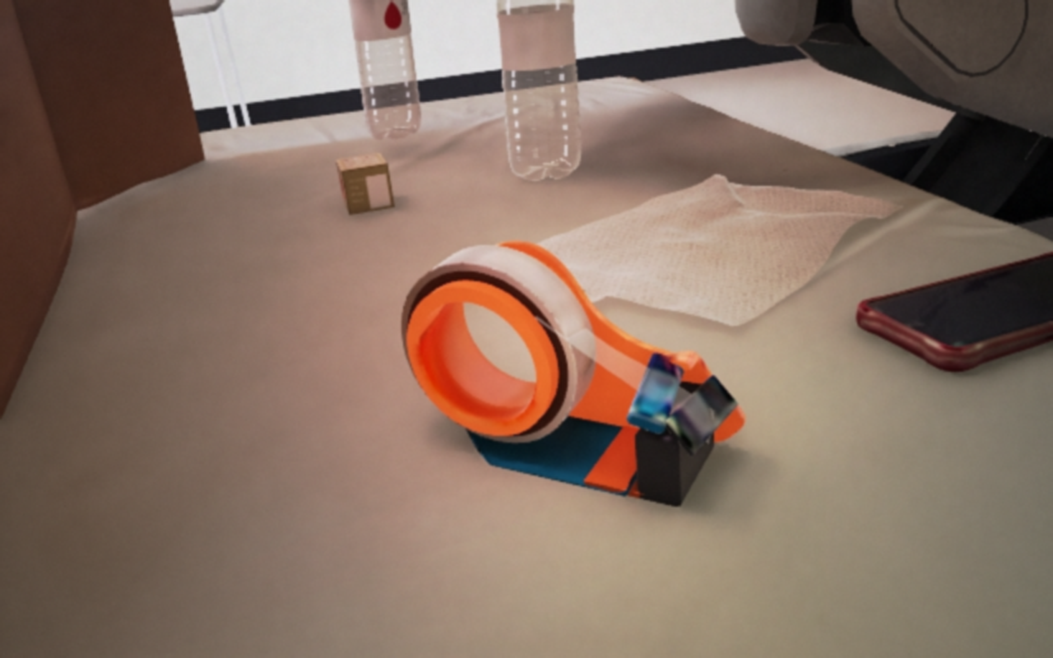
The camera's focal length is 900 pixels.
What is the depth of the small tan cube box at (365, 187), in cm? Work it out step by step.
True span ≈ 5.2 cm
Edges: (360, 156), (370, 210)
Span in pixels = sqrt((370 - 360)^2 + (210 - 156)^2) = 55 px
Distance = focal length * true span / span in pixels = 900 * 5.2 / 55 = 85.1 cm
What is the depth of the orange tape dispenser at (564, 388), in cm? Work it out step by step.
True span ≈ 15.6 cm
Edges: (413, 284), (695, 479)
Span in pixels = sqrt((695 - 413)^2 + (479 - 284)^2) = 343 px
Distance = focal length * true span / span in pixels = 900 * 15.6 / 343 = 40.9 cm
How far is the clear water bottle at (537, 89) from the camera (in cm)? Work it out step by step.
True span ≈ 6.8 cm
Edges: (503, 91), (577, 87)
Span in pixels = sqrt((577 - 503)^2 + (91 - 87)^2) = 74 px
Distance = focal length * true span / span in pixels = 900 * 6.8 / 74 = 82.7 cm
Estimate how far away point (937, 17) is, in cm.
80.8
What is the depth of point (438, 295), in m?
0.407
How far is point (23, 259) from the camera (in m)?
0.634
